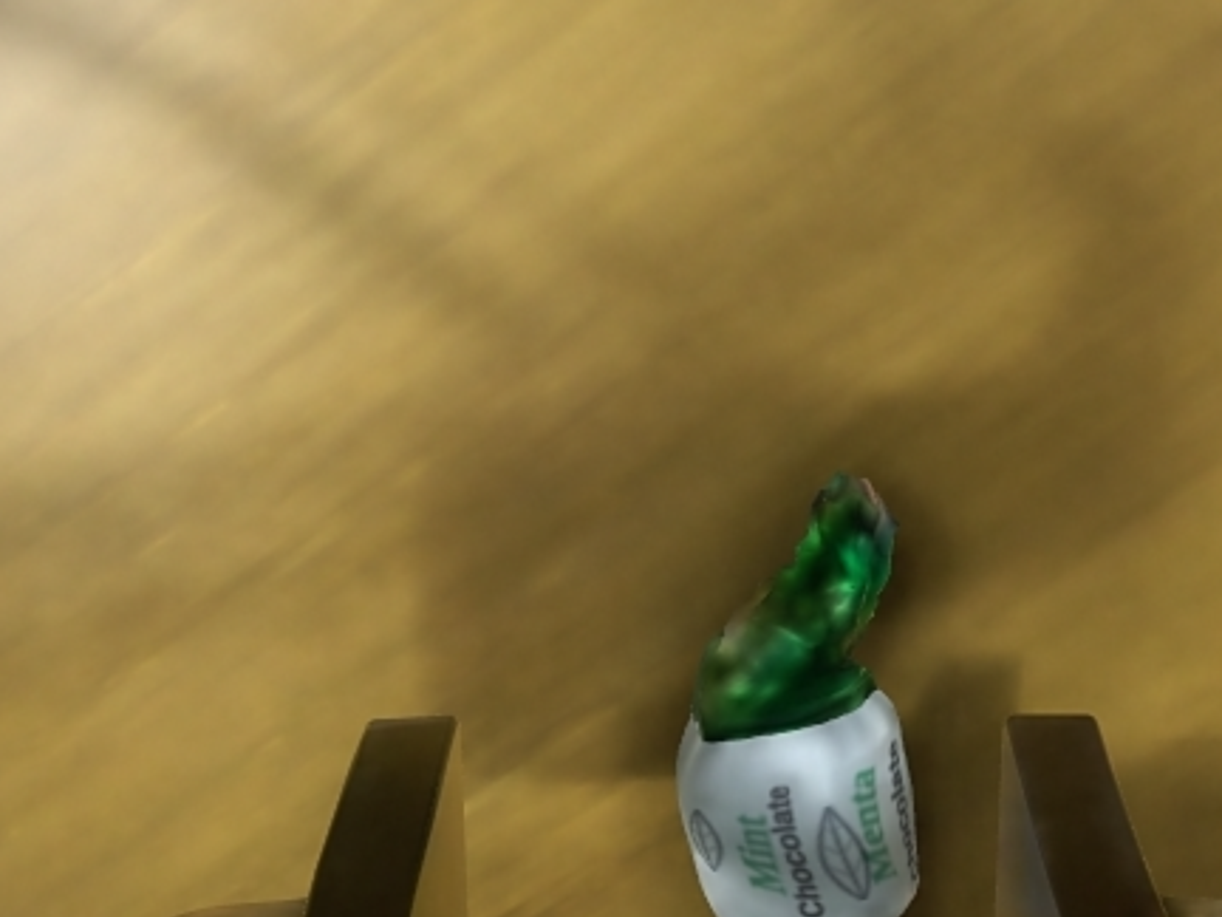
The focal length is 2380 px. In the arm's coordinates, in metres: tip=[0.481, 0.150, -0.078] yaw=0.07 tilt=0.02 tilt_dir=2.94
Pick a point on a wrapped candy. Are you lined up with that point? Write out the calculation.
Wrapped candy: at (807, 830)
Spot straight below the gripper: (732, 781)
Gap right in the picture ≈ 0.007 m
Gap up in the picture ≈ -0.004 m
Picture right, in the arm's axes = (cos(yaw), sin(yaw)) = (cos(0.07), sin(0.07)) = (0.998, 0.070)
Picture up, in the arm's axes = (-sin(yaw), cos(yaw)) = (-0.070, 0.998)
Move = gap right * picture right + gap up * picture up = 0.007 * (0.998, 0.070) + (-0.004) * (-0.070, 0.998) = (0.007, -0.004) m
New position = tip + move = (0.481, 0.150) + (0.007, -0.004) = (0.488, 0.146) m
Length of the move = sqrt(0.007^2 + (-0.004)^2) = 0.008 m
Lined up (within 0.02 m)? 0.008 < 0.02, so yes
